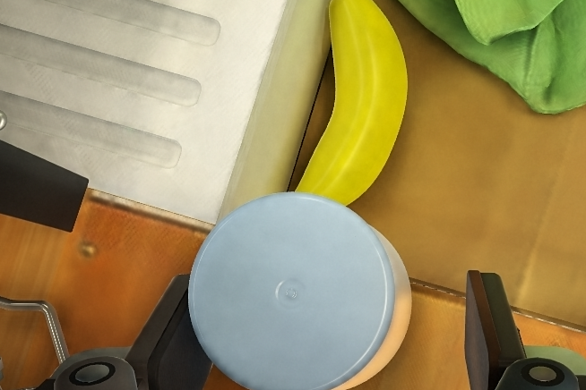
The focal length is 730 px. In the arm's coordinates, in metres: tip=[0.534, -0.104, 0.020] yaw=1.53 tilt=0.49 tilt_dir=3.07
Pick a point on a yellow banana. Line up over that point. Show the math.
Yellow banana: pixel (367, 99)
Where the gripper would land: (347, 308)
Offset right in the picture: about 0.004 m
Offset up in the picture: about 0.079 m
Picture right, in the arm's axes = (cos(yaw), sin(yaw)) = (cos(1.53), sin(1.53)) = (0.041, 0.999)
Picture up, in the arm's axes = (-sin(yaw), cos(yaw)) = (-0.999, 0.041)
Move = offset right * picture right + offset up * picture up = 0.004 * (0.041, 0.999) + 0.079 * (-0.999, 0.041) = (-0.079, 0.007) m
Target = tip + move = (0.534, -0.104) + (-0.079, 0.007) = (0.455, -0.097) m
Length of the move = sqrt((-0.079)^2 + 0.007^2) = 0.079 m
Lined up to begin with (within 0.02 m)? 0.079 >= 0.02, so no
